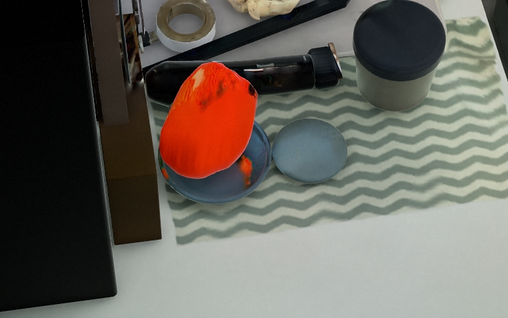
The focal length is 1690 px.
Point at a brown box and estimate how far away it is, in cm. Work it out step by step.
Location: (133, 196)
Edge pixels: (98, 123), (148, 116)
Apparent size = √((148 - 98)² + (123 - 116)²) = 50 px
Real size ≈ 4.2 cm
Distance from the camera = focal length × real size / apparent size = 1690 × 4.2 / 50 = 142.0 cm
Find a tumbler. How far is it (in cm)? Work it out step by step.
Location: (374, 89)
Edge pixels: (356, 81), (429, 90)
Apparent size = √((429 - 356)² + (90 - 81)²) = 74 px
Real size ≈ 6.7 cm
Distance from the camera = focal length × real size / apparent size = 1690 × 6.7 / 74 = 153.0 cm
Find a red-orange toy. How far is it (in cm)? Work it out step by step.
Location: (199, 116)
Edge pixels: (178, 174), (238, 75)
Apparent size = √((238 - 178)² + (174 - 75)²) = 116 px
Real size ≈ 10.1 cm
Distance from the camera = focal length × real size / apparent size = 1690 × 10.1 / 116 = 147.1 cm
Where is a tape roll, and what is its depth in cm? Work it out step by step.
Location: (174, 9)
Edge pixels: (156, 26), (215, 26)
Apparent size = 215 - 156 = 59 px
Real size ≈ 5.5 cm
Distance from the camera = focal length × real size / apparent size = 1690 × 5.5 / 59 = 157.5 cm
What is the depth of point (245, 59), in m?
1.552
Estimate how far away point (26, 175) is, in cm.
126.5
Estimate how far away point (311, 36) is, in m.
1.597
